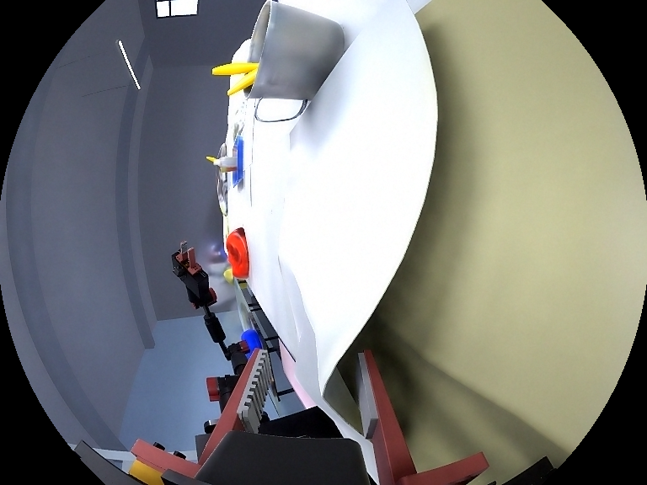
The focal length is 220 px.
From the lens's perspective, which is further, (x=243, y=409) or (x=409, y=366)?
(x=409, y=366)

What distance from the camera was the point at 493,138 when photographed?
0.280ft

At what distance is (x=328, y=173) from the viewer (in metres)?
0.226

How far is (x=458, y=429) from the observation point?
8.4 centimetres

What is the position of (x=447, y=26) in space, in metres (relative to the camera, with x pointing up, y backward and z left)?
(0.142, -0.081, -0.082)

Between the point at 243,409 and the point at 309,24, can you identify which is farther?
the point at 309,24

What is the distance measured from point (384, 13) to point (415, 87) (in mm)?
76

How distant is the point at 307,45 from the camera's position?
0.547 feet

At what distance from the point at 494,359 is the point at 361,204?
0.413 feet

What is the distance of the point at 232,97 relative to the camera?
2.613ft

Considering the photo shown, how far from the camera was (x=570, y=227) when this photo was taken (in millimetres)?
47

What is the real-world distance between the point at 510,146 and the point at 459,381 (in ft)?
0.376

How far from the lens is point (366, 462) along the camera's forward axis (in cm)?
17.8

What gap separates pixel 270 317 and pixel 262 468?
0.685m

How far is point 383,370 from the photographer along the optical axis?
0.567 ft

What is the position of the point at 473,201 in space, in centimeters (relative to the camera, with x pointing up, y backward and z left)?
(2.1, -9.8, -7.8)
